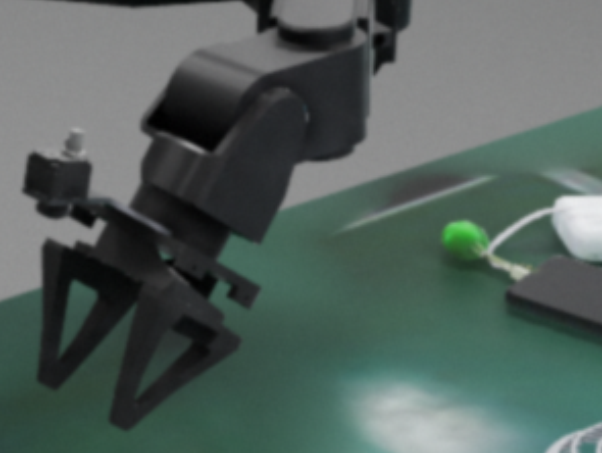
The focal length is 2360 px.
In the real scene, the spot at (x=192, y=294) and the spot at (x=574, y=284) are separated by 0.5 m, point to point.
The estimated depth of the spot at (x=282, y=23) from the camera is 1.3 m.
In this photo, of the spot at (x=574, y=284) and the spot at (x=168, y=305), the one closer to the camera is the spot at (x=168, y=305).
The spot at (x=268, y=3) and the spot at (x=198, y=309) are 0.3 m apart.
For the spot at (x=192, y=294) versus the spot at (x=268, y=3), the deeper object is the spot at (x=268, y=3).
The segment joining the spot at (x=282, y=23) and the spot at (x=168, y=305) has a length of 0.2 m.
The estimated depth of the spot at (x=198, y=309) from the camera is 1.2 m.
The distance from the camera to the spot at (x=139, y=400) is 1.3 m.
